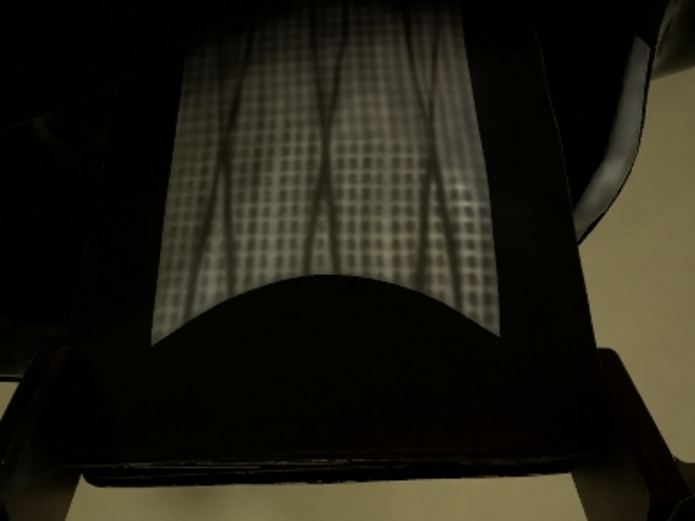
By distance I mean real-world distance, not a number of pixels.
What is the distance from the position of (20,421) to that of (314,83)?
0.269 ft

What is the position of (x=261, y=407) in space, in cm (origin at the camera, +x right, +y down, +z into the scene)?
(-1.3, 2.3, 13.6)

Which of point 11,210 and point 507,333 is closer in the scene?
point 507,333

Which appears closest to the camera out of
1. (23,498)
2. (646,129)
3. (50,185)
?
(23,498)

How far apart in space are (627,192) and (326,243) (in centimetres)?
26.8

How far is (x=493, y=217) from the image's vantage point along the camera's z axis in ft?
0.496

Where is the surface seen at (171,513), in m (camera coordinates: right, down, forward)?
(-0.057, 0.082, 0.286)

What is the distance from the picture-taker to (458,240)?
0.487 ft

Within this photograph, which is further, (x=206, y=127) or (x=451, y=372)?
(x=206, y=127)

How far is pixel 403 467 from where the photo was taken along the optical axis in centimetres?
15.1

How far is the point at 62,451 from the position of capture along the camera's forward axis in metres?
0.136

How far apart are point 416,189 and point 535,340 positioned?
3.4cm

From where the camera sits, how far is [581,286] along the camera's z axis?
14.6cm

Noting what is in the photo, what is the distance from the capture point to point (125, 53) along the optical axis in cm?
14.5

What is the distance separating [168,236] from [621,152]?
11.1 centimetres

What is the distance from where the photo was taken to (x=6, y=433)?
0.122 metres

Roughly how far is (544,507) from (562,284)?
0.668ft

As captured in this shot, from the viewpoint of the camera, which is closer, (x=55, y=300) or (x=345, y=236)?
(x=345, y=236)

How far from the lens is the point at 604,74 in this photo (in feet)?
0.952

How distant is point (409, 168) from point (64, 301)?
0.481 ft

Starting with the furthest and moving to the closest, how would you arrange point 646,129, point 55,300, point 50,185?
point 646,129 → point 50,185 → point 55,300

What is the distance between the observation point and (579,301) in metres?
0.144

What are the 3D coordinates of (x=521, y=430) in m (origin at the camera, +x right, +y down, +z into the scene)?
(0.026, 0.026, 0.134)
